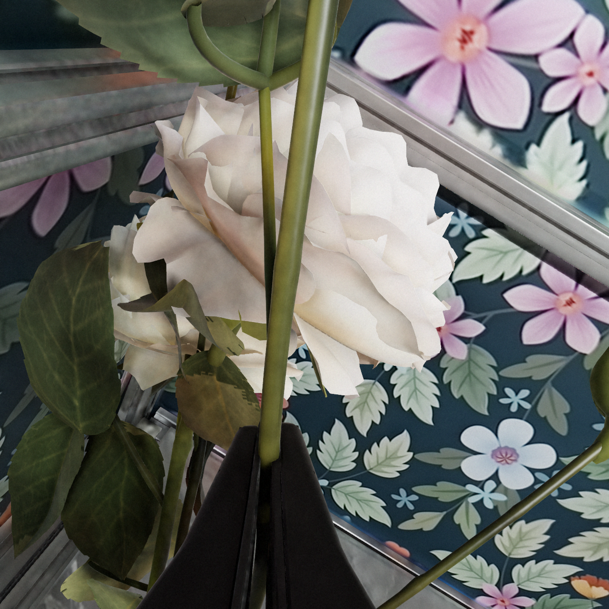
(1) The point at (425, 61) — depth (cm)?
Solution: Approx. 36.1cm
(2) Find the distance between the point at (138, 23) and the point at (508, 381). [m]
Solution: Approx. 0.451m
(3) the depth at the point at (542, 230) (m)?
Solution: Approx. 0.359m
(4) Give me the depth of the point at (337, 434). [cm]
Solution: Approx. 54.5cm
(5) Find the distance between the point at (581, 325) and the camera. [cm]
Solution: Approx. 41.7cm
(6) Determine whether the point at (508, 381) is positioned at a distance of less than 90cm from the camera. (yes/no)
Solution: Yes
